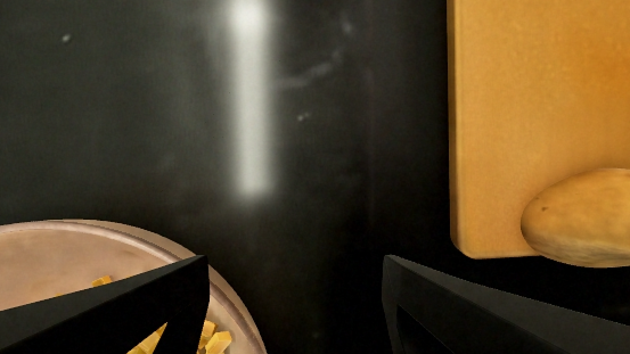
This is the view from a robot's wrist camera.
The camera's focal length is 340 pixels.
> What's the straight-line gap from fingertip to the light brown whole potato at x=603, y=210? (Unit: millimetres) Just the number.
139
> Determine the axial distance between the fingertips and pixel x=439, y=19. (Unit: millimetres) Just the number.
93
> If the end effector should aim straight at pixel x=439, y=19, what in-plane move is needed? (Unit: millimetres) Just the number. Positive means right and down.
(70, -83)
